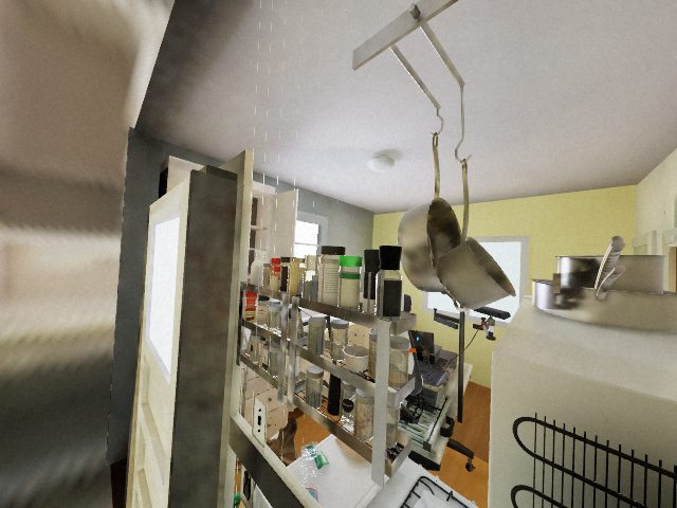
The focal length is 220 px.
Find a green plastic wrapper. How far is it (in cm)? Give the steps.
Position in the image: (313, 454)
Edges: (305, 444), (324, 472)
Size in pixels = sqrt((324 - 305)^2 + (472 - 444)^2) = 34 px
Physical size ≈ 14.1 cm
Distance from the camera = focal length * physical size / size in pixels = 220 * 14.1 / 34 = 91.2 cm
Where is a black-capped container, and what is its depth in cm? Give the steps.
Position in the image: (383, 284)
Edges: (387, 318), (390, 245)
Size in pixels = sqrt((390 - 387)^2 + (318 - 245)^2) = 73 px
Physical size ≈ 13.3 cm
Distance from the camera = focal length * physical size / size in pixels = 220 * 13.3 / 73 = 40.1 cm
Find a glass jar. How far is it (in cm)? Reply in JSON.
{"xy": [315, 389], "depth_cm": 53.8}
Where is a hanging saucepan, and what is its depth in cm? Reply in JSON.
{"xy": [476, 269], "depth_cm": 45.4}
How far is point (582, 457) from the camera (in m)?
0.275
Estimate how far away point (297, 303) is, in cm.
57.3
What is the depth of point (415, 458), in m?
1.119
